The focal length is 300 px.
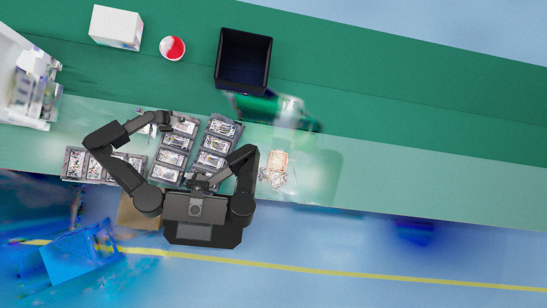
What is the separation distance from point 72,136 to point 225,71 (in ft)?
3.328

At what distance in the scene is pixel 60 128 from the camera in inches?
70.16

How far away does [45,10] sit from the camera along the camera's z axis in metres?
1.820

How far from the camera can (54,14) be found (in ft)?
5.994

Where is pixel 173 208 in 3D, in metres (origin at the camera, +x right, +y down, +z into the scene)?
(-0.423, 0.231, 1.248)

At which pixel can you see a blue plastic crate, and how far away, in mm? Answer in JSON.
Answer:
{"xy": [63, 255], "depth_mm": 1991}

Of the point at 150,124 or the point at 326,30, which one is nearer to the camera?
the point at 150,124

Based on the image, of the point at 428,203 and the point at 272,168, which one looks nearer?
the point at 272,168

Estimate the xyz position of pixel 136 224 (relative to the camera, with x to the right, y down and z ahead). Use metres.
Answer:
(-1.038, 0.532, 2.236)

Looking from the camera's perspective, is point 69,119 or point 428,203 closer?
point 69,119

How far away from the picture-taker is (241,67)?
1.979 m

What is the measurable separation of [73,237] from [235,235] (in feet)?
3.667

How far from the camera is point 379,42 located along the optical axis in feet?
7.122

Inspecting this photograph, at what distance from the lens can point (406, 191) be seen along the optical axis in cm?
211.2

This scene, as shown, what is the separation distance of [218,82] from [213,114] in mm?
201

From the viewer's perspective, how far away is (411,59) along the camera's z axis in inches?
86.70

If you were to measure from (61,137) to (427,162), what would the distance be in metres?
2.437

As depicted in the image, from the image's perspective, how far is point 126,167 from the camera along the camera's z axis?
51.01 inches
